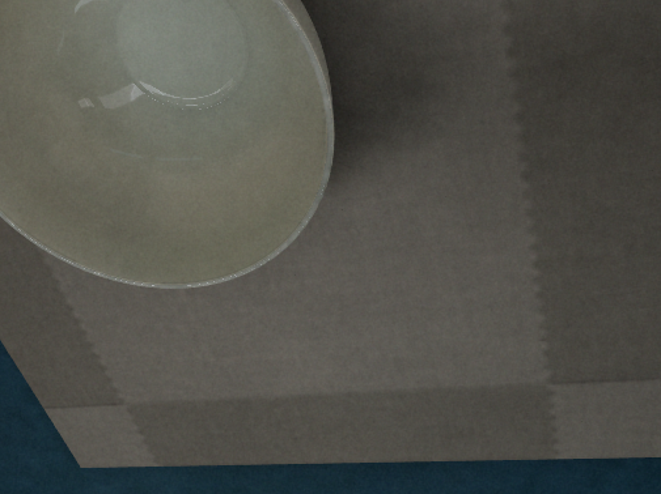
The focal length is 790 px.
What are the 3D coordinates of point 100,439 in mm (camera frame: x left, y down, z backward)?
(121, 102, -405)

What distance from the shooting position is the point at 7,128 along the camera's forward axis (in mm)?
247

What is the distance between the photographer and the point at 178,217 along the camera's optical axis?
0.268 metres

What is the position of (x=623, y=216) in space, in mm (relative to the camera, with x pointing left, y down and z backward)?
(-101, -11, -282)

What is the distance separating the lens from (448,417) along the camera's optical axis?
0.356 meters

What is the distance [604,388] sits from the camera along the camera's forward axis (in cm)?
33.2

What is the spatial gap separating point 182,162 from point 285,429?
0.159 meters

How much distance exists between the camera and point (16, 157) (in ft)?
0.819

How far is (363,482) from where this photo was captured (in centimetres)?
39.8

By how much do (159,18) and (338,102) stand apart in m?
0.066

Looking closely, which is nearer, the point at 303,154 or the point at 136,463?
the point at 303,154

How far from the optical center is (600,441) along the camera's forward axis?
1.150 feet

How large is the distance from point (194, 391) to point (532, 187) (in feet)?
0.609

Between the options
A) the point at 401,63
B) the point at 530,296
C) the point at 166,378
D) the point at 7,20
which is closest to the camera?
the point at 7,20

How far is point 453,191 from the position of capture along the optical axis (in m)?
0.285

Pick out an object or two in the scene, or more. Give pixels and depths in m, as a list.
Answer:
- white bowl [144,127]: 0.274 m

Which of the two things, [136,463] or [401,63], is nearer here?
[401,63]

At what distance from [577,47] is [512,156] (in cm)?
4.2
